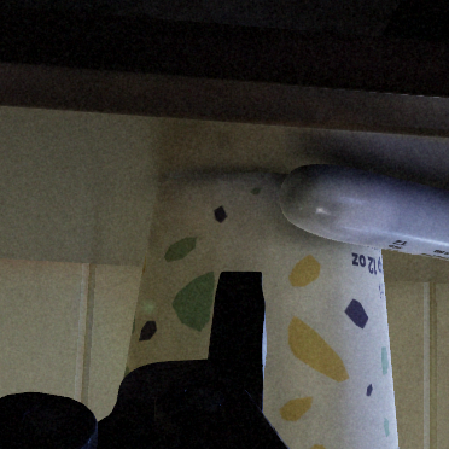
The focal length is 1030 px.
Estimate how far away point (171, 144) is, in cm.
23.2
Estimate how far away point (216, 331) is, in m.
0.146
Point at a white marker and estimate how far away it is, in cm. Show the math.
Location: (402, 209)
Opposite edges: (405, 253), (420, 183)
Apparent size = √((420 − 405)² + (253 − 183)²) = 72 px
Real size ≈ 1.8 cm
Distance = focal length × real size ÷ apparent size = 1030 × 1.8 ÷ 72 = 25.8 cm
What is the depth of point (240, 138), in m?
0.224
